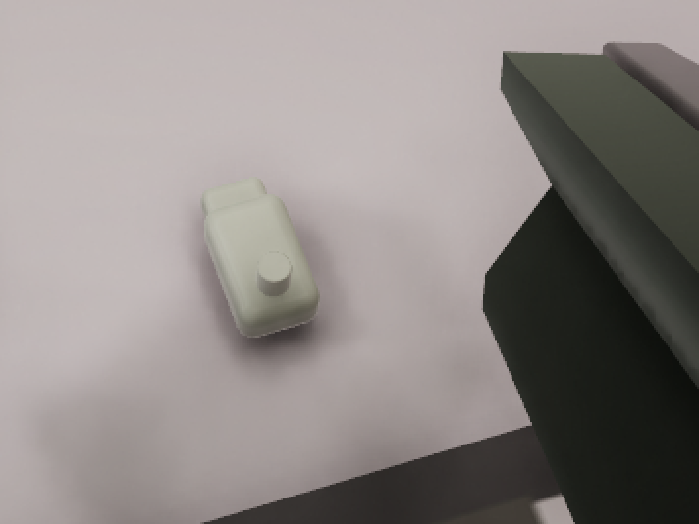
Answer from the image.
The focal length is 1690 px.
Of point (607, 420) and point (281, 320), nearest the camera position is point (607, 420).
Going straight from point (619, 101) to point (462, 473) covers 4 centimeters.
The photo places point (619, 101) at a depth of 11 centimeters.
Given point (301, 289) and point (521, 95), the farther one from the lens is point (301, 289).
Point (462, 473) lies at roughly 14 centimeters from the camera.
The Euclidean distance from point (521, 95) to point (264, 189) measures 4 centimeters.
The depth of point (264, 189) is 15 centimeters.
